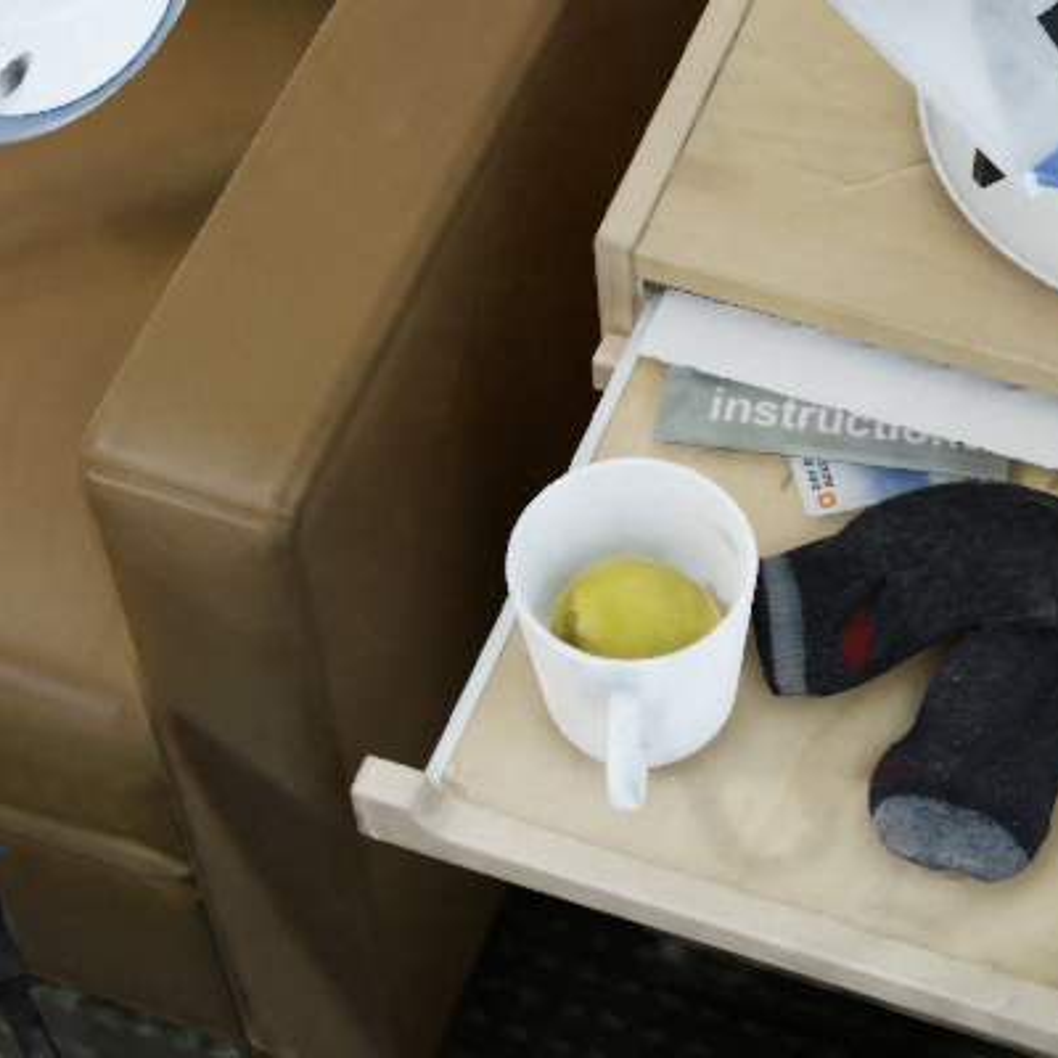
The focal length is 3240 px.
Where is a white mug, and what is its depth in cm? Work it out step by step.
Location: (620, 731)
Opposite edges: (598, 463), (694, 751)
Span in pixels = sqrt((694 - 598)^2 + (751 - 463)^2) = 304 px
True span: about 12.3 cm
Distance from the camera = focal length * true span / span in pixels = 3240 * 12.3 / 304 = 131.1 cm
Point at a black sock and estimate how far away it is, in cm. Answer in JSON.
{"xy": [966, 543], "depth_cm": 133.1}
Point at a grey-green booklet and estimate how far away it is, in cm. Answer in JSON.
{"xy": [691, 411], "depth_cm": 140.7}
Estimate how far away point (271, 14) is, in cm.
187.3
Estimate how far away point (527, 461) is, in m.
1.728
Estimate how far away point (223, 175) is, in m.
1.805
